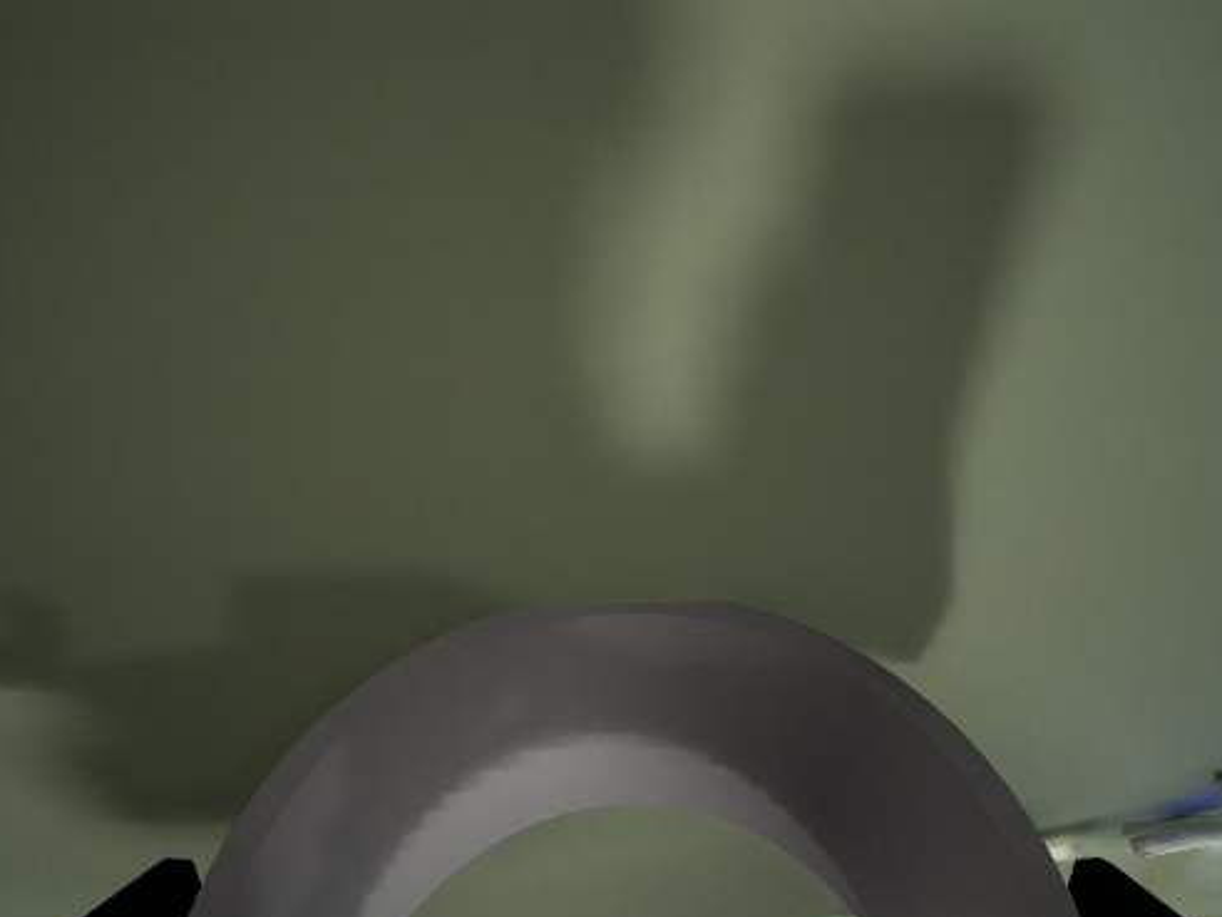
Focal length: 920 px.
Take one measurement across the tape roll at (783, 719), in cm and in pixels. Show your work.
Physical span ≈ 7.9 cm
Edge pixels: (253, 797), (1015, 797)
Span in pixels = 1015 - 253 = 762 px
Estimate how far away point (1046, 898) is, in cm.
8.8
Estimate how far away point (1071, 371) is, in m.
0.094
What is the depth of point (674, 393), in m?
0.093
